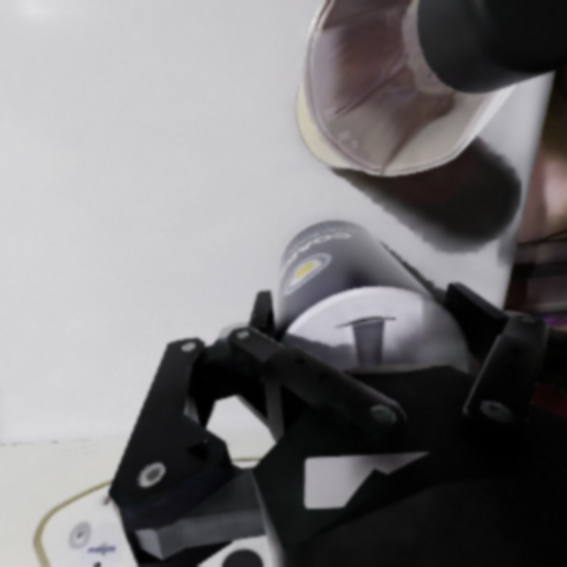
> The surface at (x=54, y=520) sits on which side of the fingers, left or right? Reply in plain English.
In this image, the surface at (x=54, y=520) sits on the gripper's left.
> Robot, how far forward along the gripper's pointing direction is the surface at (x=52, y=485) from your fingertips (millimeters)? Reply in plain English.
Moving straight along its axis, the tool tip reaches the level of the surface at (x=52, y=485) after 51 mm.
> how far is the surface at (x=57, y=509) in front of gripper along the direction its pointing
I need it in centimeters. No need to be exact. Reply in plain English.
Moving straight along its axis, the tool tip reaches the level of the surface at (x=57, y=509) after 3 cm.
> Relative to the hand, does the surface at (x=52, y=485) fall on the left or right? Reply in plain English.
Measured against the claw, the surface at (x=52, y=485) lies left.
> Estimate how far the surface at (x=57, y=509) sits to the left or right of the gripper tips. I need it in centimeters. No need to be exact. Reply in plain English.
I need to move sideways to line up with the surface at (x=57, y=509), and the move is 24 cm left.
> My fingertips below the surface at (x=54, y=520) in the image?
No.
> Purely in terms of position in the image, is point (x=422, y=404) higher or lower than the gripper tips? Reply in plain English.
In the image, point (x=422, y=404) appears lower than the gripper tips.
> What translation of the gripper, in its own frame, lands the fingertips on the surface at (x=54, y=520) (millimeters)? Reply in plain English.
In the end effector's own frame, reaching the surface at (x=54, y=520) takes a move of 241 mm left, 230 mm down and 26 mm forward.
